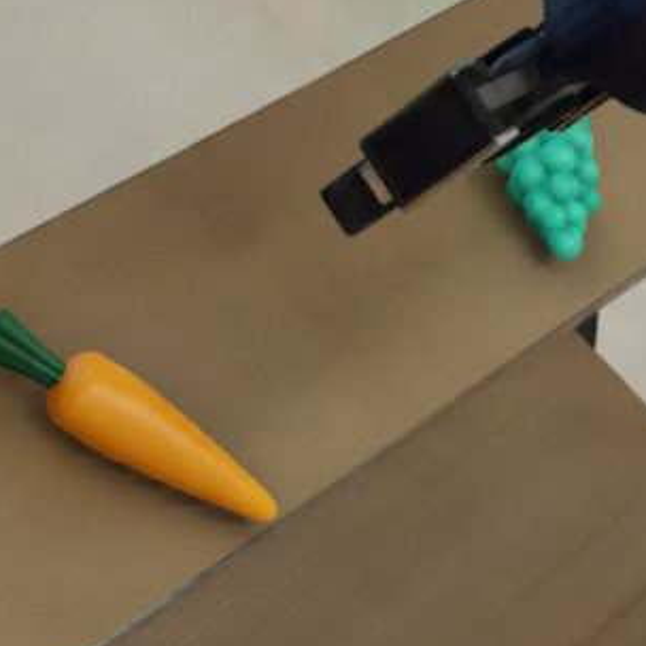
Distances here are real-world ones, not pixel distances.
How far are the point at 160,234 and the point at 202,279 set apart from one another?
2.4 centimetres

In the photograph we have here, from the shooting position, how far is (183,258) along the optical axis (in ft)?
5.192

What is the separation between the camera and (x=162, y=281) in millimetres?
1566

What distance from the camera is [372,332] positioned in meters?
1.618

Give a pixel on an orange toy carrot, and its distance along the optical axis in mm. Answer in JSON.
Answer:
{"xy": [120, 426], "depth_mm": 1460}

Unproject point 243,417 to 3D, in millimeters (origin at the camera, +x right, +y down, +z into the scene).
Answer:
(-30, 36, 1538)

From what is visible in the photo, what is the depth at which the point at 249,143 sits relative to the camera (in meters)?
1.656

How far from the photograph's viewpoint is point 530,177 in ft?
5.604

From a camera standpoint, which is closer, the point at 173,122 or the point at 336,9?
the point at 173,122

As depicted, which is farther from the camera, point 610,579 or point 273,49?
point 273,49

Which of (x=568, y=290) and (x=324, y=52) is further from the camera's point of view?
(x=324, y=52)

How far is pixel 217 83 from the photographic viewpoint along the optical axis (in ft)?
10.299

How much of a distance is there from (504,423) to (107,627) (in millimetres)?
464

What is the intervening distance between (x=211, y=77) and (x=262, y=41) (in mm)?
85

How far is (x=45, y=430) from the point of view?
1472mm

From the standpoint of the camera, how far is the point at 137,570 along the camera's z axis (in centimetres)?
144.9

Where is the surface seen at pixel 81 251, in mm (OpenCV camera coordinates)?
(-92, -27, 1551)

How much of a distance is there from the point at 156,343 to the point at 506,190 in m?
0.250
